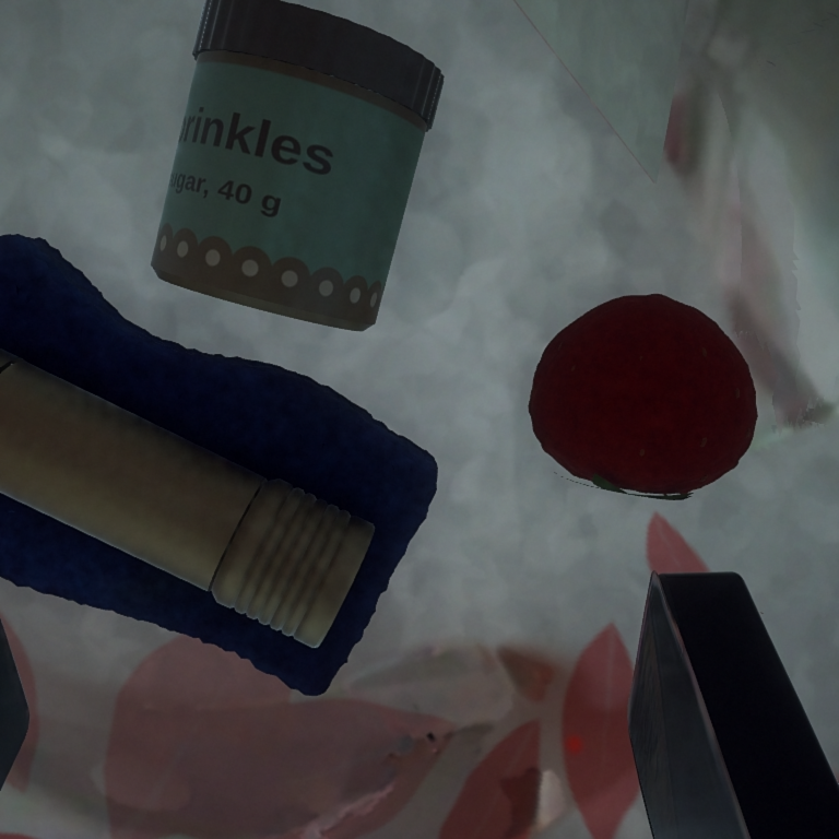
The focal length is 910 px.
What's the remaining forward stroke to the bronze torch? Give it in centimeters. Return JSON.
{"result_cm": 7.5}
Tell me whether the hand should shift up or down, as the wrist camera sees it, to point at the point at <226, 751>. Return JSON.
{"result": "down"}
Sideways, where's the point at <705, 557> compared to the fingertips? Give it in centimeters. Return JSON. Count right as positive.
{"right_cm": 7.6}
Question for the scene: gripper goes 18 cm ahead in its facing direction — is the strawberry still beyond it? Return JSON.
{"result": false}
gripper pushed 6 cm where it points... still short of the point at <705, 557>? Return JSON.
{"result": true}
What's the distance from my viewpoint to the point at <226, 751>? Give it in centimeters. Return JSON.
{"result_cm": 22.4}
